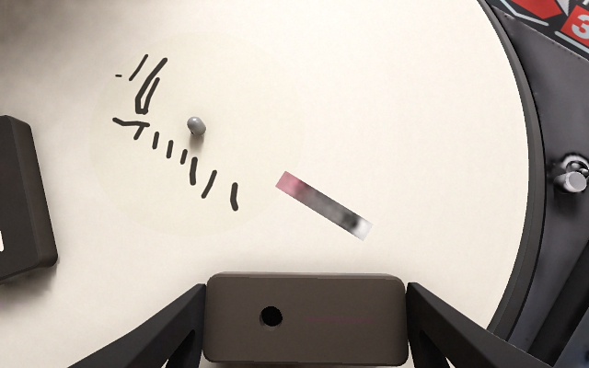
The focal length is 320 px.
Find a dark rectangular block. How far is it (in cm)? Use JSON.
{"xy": [331, 331], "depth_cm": 10.6}
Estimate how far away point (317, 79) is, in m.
0.150
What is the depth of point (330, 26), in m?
0.156
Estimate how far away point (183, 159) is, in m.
0.143
